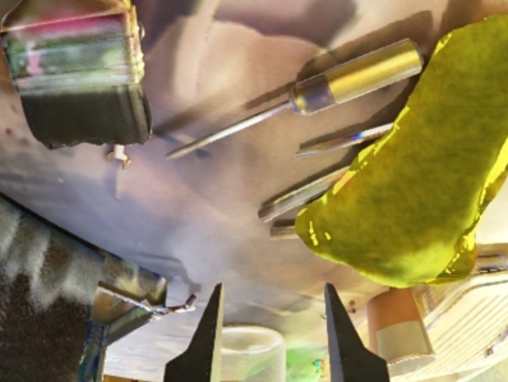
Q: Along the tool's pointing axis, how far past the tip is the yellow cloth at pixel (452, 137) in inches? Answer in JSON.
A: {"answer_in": 2.7}
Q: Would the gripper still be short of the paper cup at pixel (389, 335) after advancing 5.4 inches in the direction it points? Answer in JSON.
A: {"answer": false}
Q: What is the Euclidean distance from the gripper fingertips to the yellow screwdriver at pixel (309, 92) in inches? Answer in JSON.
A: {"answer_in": 3.9}
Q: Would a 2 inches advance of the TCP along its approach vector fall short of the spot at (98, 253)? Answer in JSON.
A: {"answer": true}
